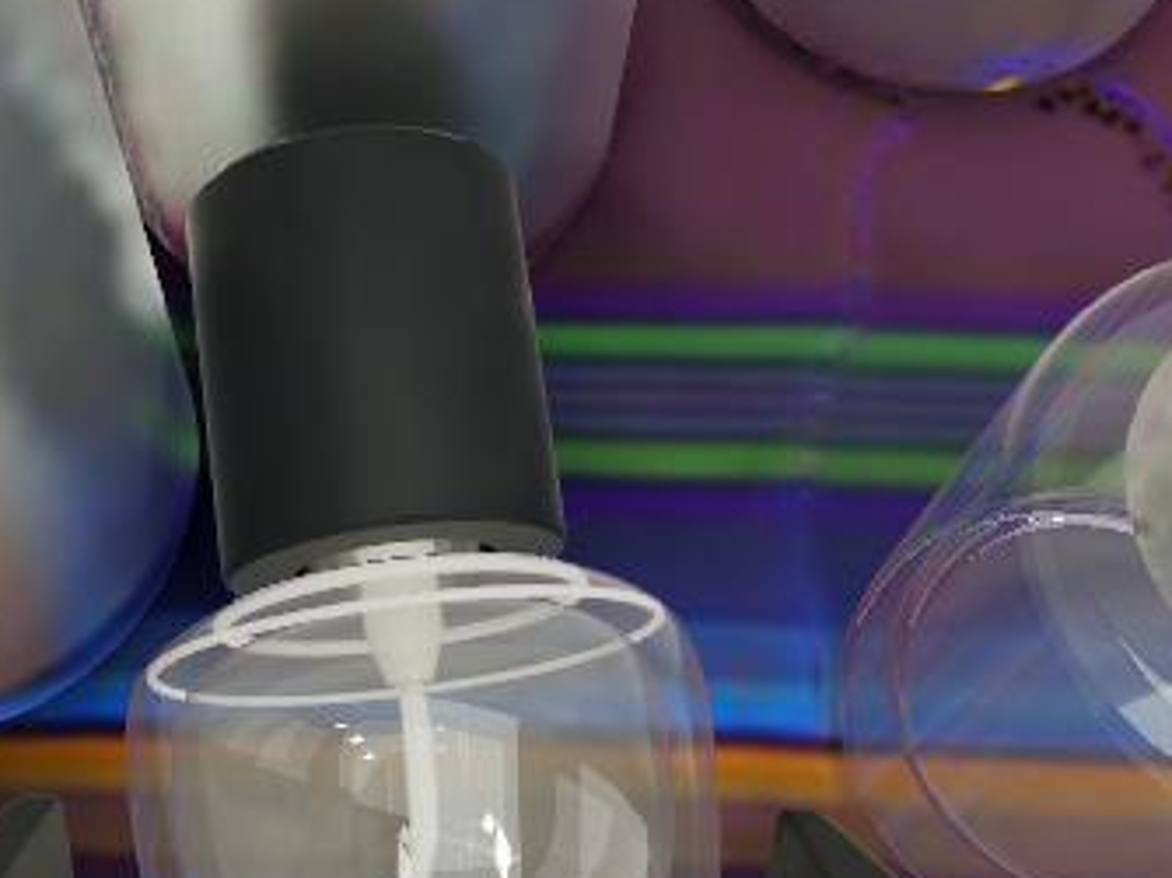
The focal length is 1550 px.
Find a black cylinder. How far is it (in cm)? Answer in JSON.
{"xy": [358, 397], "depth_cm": 11.3}
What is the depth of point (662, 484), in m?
0.153
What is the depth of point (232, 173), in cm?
12.0
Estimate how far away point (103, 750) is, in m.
0.144
